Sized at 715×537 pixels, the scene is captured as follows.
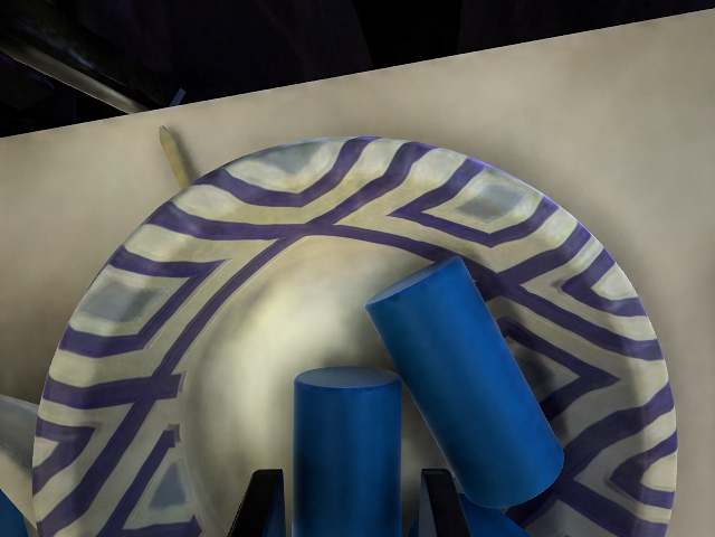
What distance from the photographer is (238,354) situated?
0.132 m

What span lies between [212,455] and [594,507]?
105 mm

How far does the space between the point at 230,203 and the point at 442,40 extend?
0.332 metres

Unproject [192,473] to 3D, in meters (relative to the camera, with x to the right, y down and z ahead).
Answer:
(-0.046, 0.058, 0.124)

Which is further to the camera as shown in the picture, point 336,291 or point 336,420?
point 336,291

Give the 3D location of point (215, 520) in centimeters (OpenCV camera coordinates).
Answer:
(-4.0, 7.1, 12.5)

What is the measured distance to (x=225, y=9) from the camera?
3.066 feet

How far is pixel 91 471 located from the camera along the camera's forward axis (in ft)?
0.319

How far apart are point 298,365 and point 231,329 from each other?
2.3cm

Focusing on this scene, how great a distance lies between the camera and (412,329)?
0.107 meters

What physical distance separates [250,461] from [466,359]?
0.238ft

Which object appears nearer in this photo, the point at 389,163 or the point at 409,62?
the point at 389,163

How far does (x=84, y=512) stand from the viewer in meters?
0.095

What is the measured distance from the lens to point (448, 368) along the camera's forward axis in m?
0.107

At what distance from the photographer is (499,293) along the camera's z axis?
128 millimetres

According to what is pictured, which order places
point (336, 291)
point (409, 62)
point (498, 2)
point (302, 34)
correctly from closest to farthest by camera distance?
1. point (336, 291)
2. point (409, 62)
3. point (498, 2)
4. point (302, 34)

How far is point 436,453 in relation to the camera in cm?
13.7
